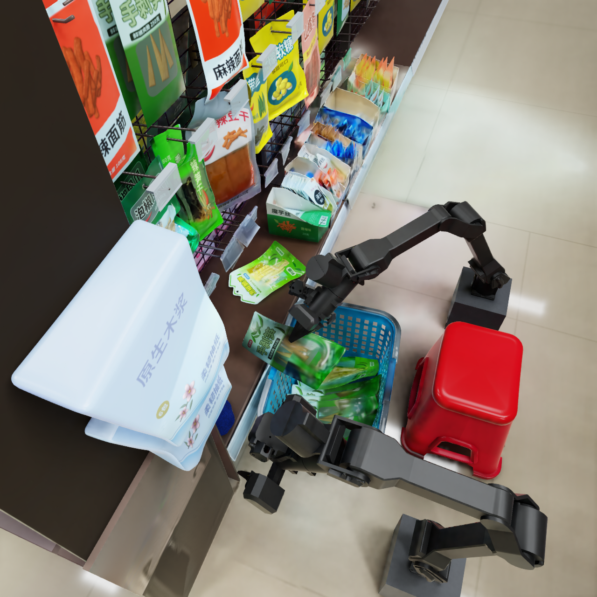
What depth does the camera see the green snack packet at pixel (272, 266) at (centimeters)? Leave out the unit.
146.9
How far away does the bamboo packet at pixel (261, 340) sit from the point where this was shot (centimeters)? Leave out the unit.
116.3
The white tissue pack at pixel (153, 320) is how far from the camera (centimeters)? Leave out the unit.
47.3
What is the distance between the camera and the spot at pixel (283, 65) (centimeters)? Leave out the unit.
124.3
Distance of the spot at pixel (472, 377) from the lens (centimeters)? Leave out the unit.
114.2
